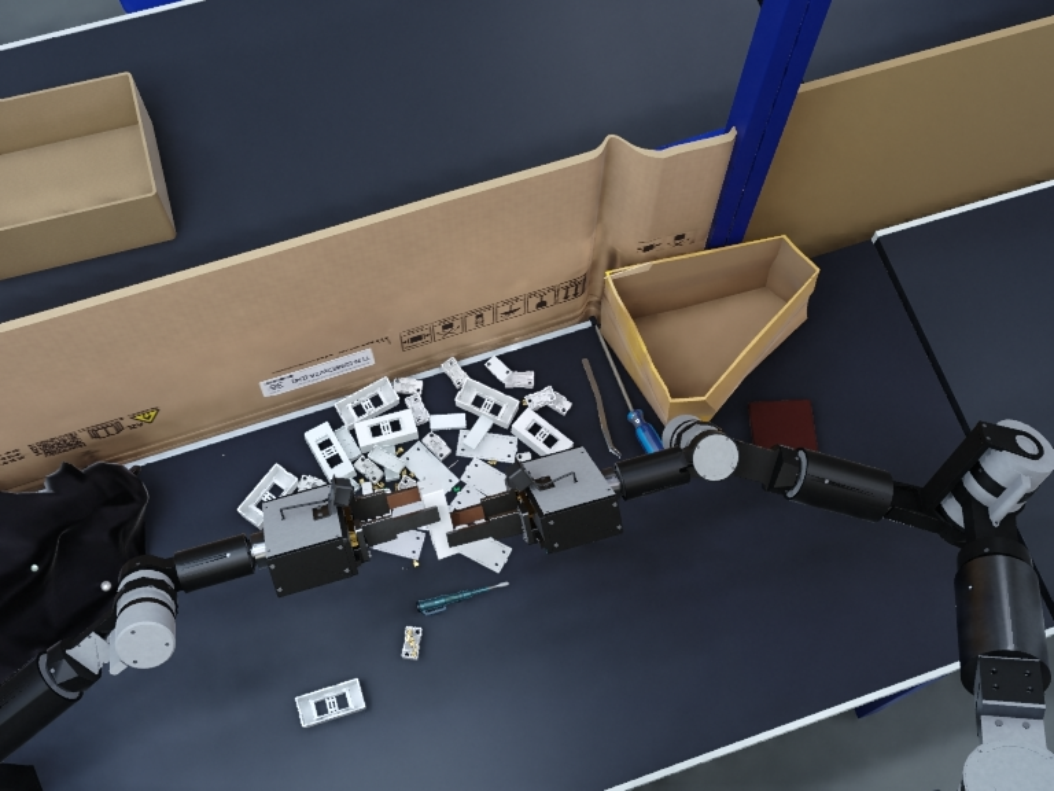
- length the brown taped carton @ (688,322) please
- 0.9ft.
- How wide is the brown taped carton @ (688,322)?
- 0.6ft.
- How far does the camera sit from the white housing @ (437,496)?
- 4.5ft.
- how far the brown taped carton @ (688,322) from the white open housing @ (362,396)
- 1.5ft.
